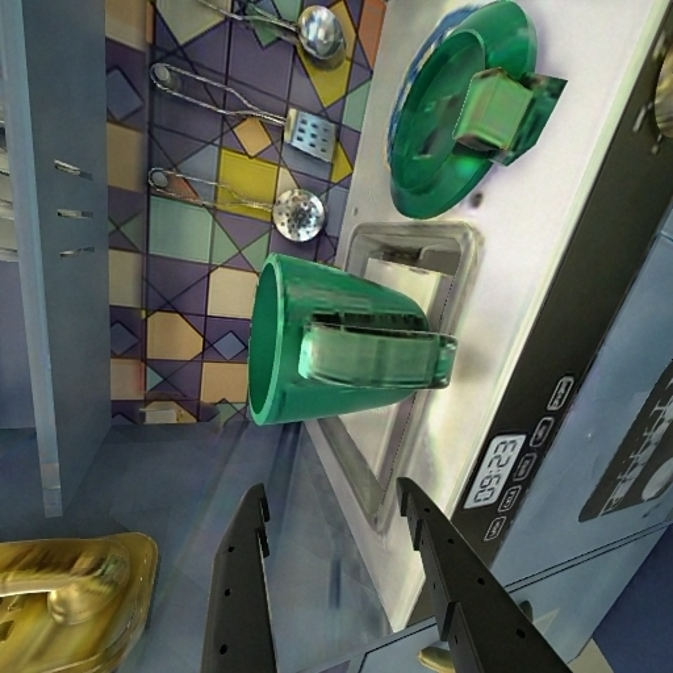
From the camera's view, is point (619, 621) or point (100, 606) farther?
point (619, 621)

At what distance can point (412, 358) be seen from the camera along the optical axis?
116mm

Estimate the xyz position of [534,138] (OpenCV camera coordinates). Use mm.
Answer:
(85, -85, 123)

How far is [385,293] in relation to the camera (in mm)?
169

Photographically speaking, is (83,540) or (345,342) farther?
(83,540)

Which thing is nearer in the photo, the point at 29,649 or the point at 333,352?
the point at 333,352

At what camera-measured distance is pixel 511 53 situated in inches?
4.88

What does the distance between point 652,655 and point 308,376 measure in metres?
0.612

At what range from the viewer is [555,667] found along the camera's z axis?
53 millimetres

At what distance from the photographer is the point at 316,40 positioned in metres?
0.244

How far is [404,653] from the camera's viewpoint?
197 mm

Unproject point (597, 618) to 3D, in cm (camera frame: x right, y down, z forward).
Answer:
(34.9, 37.7, 38.2)

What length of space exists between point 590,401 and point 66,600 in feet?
0.982

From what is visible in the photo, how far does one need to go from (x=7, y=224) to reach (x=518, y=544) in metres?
0.428

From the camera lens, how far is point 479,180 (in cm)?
14.5

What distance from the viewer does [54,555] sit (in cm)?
14.4

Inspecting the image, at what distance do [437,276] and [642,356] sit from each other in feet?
0.431

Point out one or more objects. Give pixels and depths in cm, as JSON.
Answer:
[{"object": "blue door", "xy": [581, 603], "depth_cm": 32.5}, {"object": "silver slotted spatula", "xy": [313, 142], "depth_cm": 25.9}, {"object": "green container", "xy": [312, 366], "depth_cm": 11.8}, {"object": "silver skimmer", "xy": [306, 210], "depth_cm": 28.4}, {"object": "silver ladle", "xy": [316, 24], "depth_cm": 23.7}, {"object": "gold telephone handset", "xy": [96, 573], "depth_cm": 14.8}]
